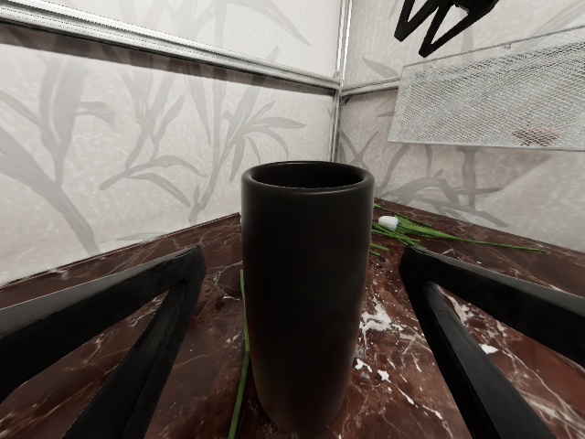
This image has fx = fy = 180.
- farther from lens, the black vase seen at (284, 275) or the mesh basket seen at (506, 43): The mesh basket
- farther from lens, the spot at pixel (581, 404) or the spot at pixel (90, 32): The spot at pixel (90, 32)
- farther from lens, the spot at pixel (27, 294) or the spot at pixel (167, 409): The spot at pixel (27, 294)
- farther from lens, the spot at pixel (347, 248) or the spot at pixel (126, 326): The spot at pixel (126, 326)
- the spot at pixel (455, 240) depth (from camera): 409 millimeters
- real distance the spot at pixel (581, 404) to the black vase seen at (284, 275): 327 millimeters
